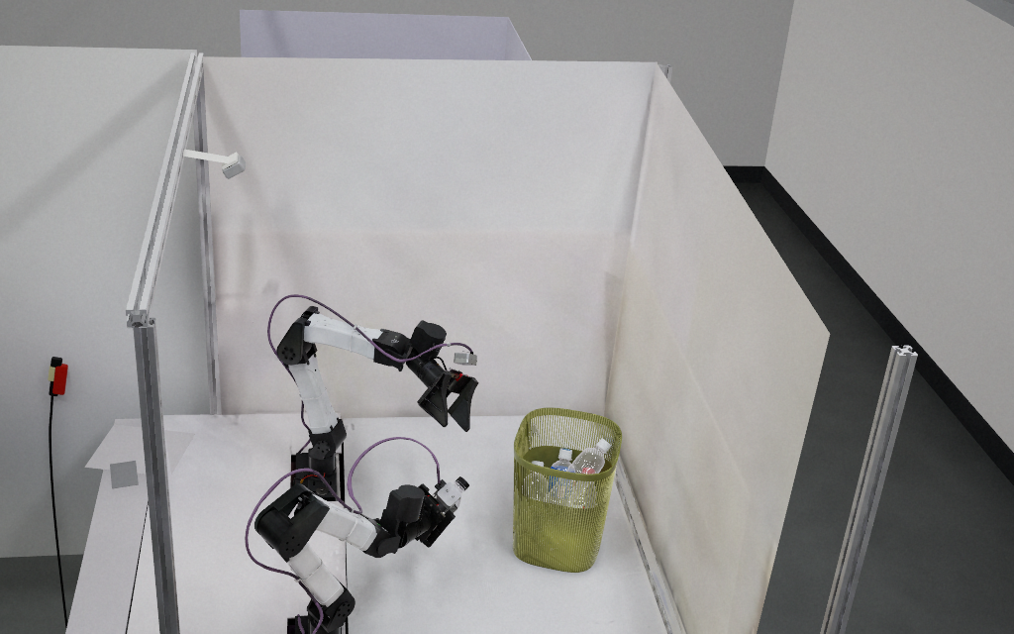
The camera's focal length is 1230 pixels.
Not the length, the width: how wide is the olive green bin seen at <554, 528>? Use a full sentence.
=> Edge to edge, the olive green bin seen at <554, 528> spans about 0.22 meters.
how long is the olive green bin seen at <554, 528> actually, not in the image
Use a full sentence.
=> Tip to tip, the olive green bin seen at <554, 528> measures about 0.38 meters.
